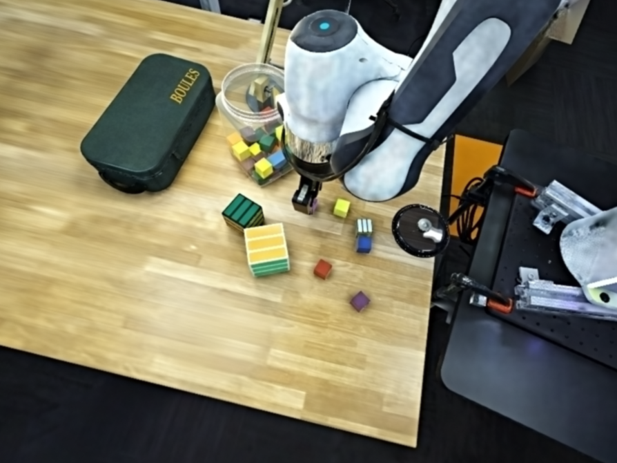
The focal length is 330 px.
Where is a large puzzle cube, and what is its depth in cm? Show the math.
Location: (264, 247)
Edge pixels: (247, 253), (286, 246)
Size in pixels = sqrt((286 - 247)**2 + (253 - 246)**2) = 40 px
Actual size ~ 6.8 cm
Depth = focal length * actual size / size in pixels = 330 * 6.8 / 40 = 56.1 cm
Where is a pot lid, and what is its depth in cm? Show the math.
Location: (434, 233)
Edge pixels: (399, 209), (441, 252)
Size in pixels = sqrt((441 - 399)**2 + (252 - 209)**2) = 60 px
Actual size ~ 12.3 cm
Depth = focal length * actual size / size in pixels = 330 * 12.3 / 60 = 67.7 cm
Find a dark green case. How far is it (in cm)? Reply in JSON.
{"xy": [174, 109], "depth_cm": 67.7}
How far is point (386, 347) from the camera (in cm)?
59.5
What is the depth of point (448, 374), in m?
0.546
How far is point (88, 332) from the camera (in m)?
0.564
